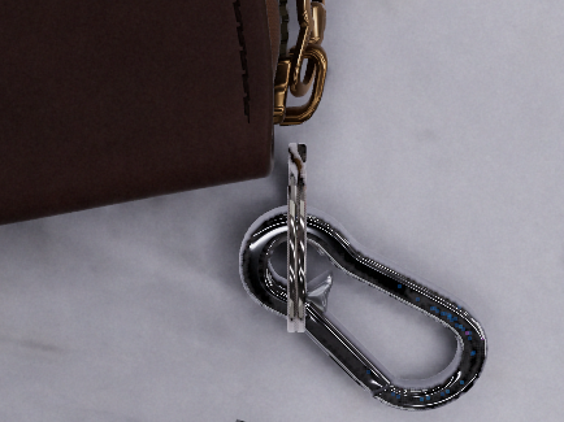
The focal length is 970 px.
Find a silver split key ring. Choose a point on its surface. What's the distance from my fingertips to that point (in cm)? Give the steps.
Where the fingertips would meet: at (335, 421), depth ≈ 14.4 cm
Silver split key ring: at (300, 277), depth ≈ 13.8 cm
Ahead = object depth - fingertip depth = 13.8 - 14.4 = -0.6 cm
Right of the fingertips ≈ -0.5 cm
Down from the fingertips ≈ -2.1 cm
Straight-line distance = sqrt(ahead^2 + right^2 + down^2) = sqrt((-0.6)^2 + (-0.5)^2 + (-2.1)^2) = 2.2 cm
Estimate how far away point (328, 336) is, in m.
0.169
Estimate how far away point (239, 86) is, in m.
0.130
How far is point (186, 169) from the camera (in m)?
0.135
